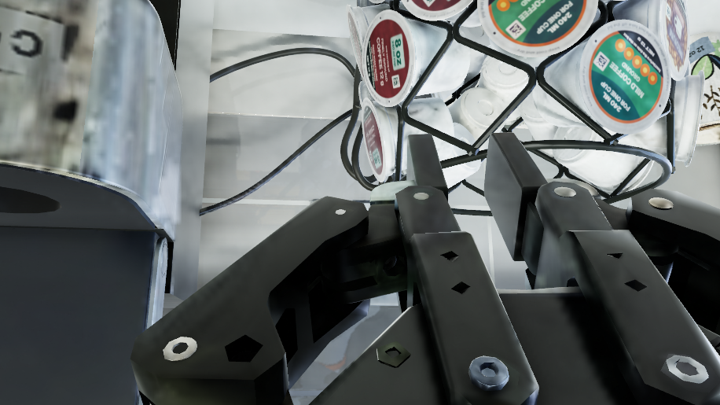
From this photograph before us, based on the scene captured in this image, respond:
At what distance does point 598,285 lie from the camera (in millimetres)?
91

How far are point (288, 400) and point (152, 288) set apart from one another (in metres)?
0.242

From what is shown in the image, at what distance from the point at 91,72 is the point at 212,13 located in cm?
38.1

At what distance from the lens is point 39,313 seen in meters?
0.289

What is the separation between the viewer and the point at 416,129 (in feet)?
1.017

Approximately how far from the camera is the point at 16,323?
285 millimetres

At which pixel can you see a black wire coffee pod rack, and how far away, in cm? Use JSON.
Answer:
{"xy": [473, 152], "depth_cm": 26.4}

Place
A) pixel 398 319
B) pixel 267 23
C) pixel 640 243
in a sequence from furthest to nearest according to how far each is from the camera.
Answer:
pixel 267 23 → pixel 640 243 → pixel 398 319

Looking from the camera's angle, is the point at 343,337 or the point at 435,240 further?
the point at 343,337

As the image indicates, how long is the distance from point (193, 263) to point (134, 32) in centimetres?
27.1

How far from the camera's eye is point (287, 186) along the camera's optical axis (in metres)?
0.630

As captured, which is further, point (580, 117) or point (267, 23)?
point (267, 23)

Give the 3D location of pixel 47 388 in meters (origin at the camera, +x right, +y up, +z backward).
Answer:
(-0.157, -0.093, -0.277)

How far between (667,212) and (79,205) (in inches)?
9.18

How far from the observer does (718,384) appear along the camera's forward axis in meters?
0.072

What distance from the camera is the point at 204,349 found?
8.4 centimetres

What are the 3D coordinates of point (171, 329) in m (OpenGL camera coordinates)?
(-0.030, -0.020, -0.089)

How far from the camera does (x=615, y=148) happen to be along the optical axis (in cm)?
25.5
